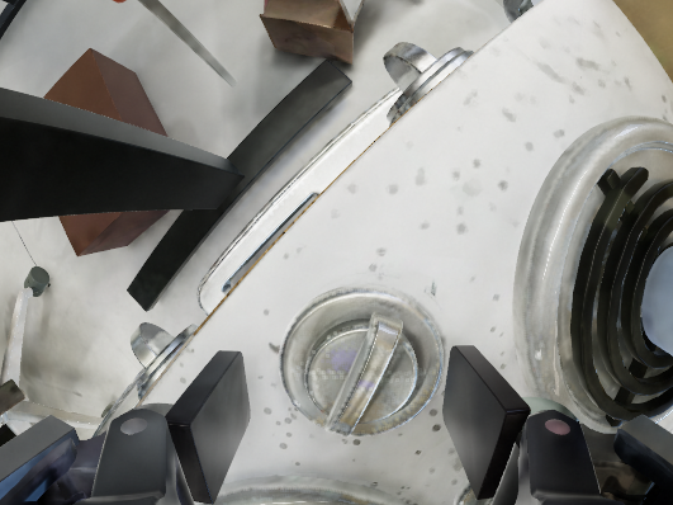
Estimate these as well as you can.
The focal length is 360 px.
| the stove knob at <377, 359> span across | 3 centimetres. |
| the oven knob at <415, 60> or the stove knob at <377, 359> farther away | The oven knob. |
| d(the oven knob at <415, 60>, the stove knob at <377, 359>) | 12 centimetres. |
